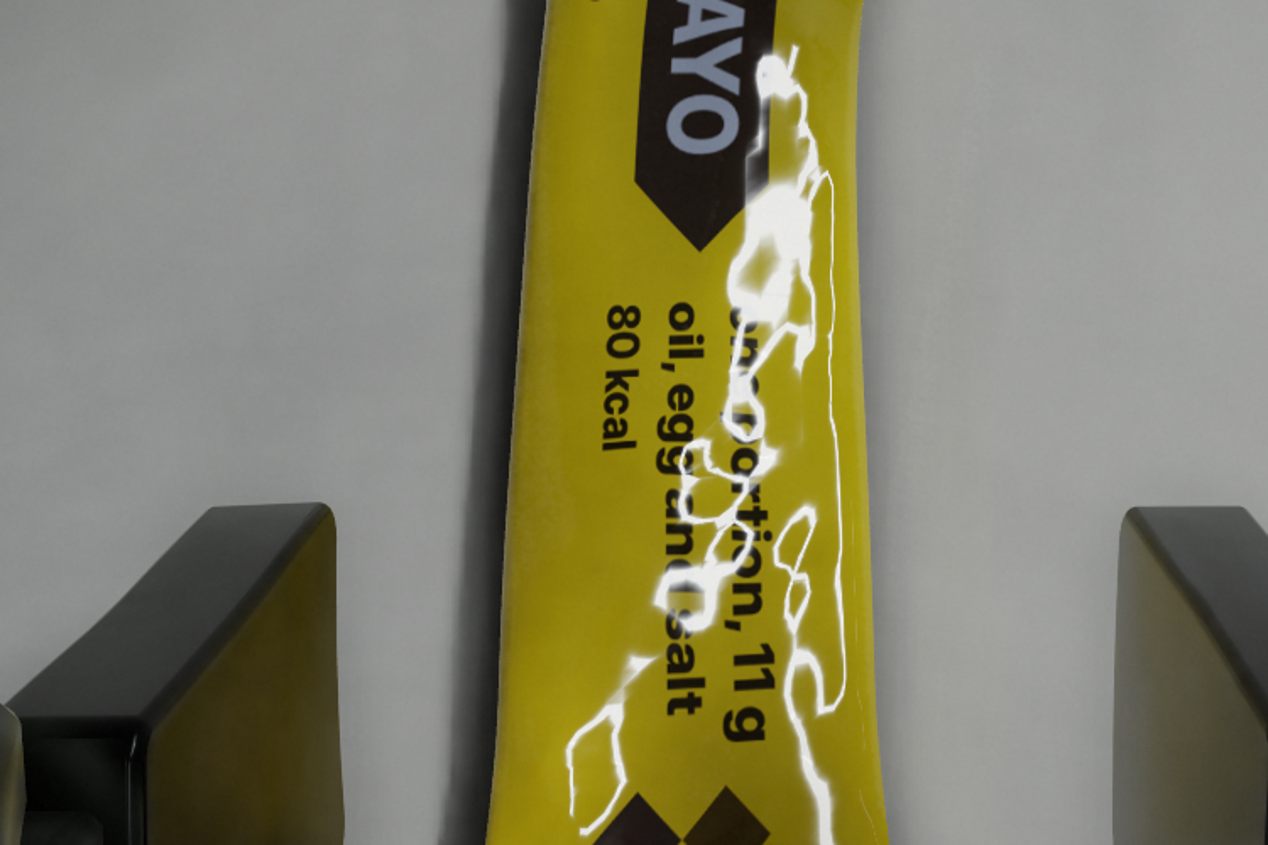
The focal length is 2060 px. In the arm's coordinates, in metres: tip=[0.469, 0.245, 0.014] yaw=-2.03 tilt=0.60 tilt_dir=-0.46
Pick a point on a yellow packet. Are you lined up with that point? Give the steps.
Yellow packet: at (697, 707)
Spot straight below the gripper: (744, 772)
Error right in the image: about -0.004 m
Error up in the image: about 0.005 m
Image right, in the arm's axes = (cos(yaw), sin(yaw)) = (cos(-2.03), sin(-2.03)) = (-0.443, -0.896)
Image up, in the arm's axes = (-sin(yaw), cos(yaw)) = (0.896, -0.443)
Move = error right * image right + error up * image up = -0.004 * (-0.443, -0.896) + 0.005 * (0.896, -0.443) = (0.006, 0.001) m
Goal = tip + move = (0.469, 0.245) + (0.006, 0.001) = (0.475, 0.246) m
Length of the move = sqrt(0.006^2 + 0.001^2) = 0.006 m
Lined up (within 0.02 m)? 0.006 < 0.02, so yes
